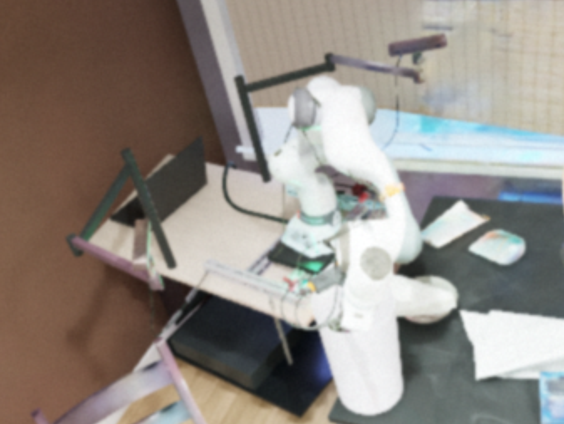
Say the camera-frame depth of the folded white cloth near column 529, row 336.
About 1.82 meters
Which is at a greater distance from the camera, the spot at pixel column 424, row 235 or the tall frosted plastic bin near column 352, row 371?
The spot at pixel column 424, row 235
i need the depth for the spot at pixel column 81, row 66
About 2.63 meters
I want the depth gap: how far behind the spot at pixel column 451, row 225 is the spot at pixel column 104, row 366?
About 0.58 meters
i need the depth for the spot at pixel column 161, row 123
About 3.08 meters
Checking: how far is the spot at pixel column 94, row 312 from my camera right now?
About 2.78 meters
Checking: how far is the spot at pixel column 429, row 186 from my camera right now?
About 3.16 meters
